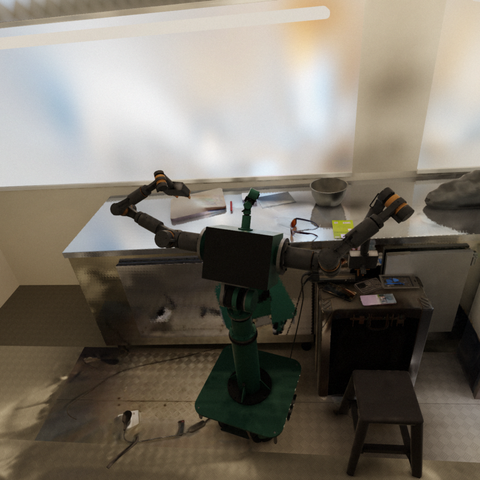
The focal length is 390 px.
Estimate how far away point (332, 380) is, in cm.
227.6
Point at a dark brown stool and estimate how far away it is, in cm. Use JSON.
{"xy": [394, 408], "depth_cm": 180.6}
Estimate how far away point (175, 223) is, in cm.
238.1
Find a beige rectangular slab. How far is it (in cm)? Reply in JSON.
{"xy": [215, 201], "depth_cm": 252.9}
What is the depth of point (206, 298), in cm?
232.2
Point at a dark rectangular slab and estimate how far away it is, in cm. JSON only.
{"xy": [345, 292], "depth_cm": 204.7}
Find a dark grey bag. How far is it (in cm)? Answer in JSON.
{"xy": [458, 196], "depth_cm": 212.1}
